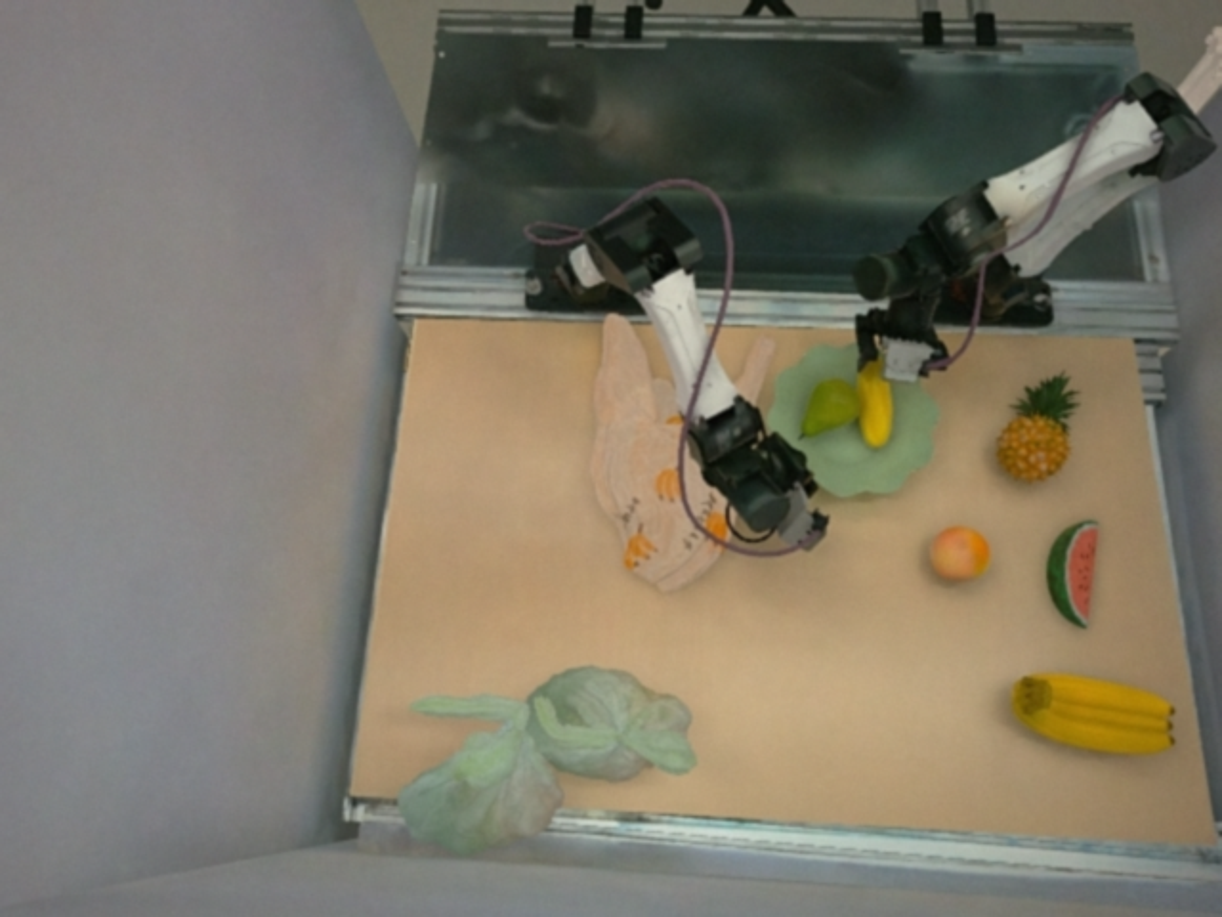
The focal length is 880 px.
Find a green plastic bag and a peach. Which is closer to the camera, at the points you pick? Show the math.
Green plastic bag: pixel (505, 774), depth ≈ 101.1 cm
Peach: pixel (948, 551), depth ≈ 117.9 cm
Comparison: 101.1 < 117.9
Closer: green plastic bag
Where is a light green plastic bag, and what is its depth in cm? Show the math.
Position in the image: (585, 707)
Edge pixels: (603, 668), (614, 782)
Size in the image = sqrt((614 - 603)^2 + (782 - 668)^2) = 115 px
True size ≈ 13.9 cm
Depth = focal length * true size / size in the image = 880 * 13.9 / 115 = 106.4 cm
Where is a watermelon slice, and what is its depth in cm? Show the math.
Position in the image: (1074, 604)
Edge pixels: (1064, 616), (1075, 523)
Size in the image = sqrt((1075 - 1064)^2 + (616 - 523)^2) = 94 px
True size ≈ 13.1 cm
Depth = focal length * true size / size in the image = 880 * 13.1 / 94 = 122.6 cm
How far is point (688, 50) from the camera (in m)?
1.531
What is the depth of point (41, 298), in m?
0.650
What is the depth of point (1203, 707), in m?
1.230
